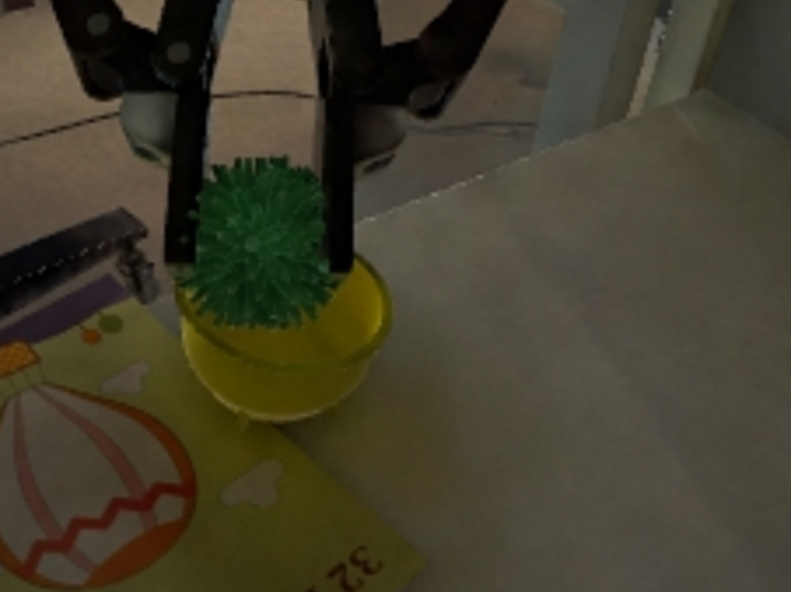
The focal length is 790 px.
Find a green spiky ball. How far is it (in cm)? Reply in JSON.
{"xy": [253, 225], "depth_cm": 15.7}
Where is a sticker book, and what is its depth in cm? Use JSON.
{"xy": [15, 450], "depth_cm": 20.2}
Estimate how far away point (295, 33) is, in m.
2.01
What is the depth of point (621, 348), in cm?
25.3
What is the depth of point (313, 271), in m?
0.16
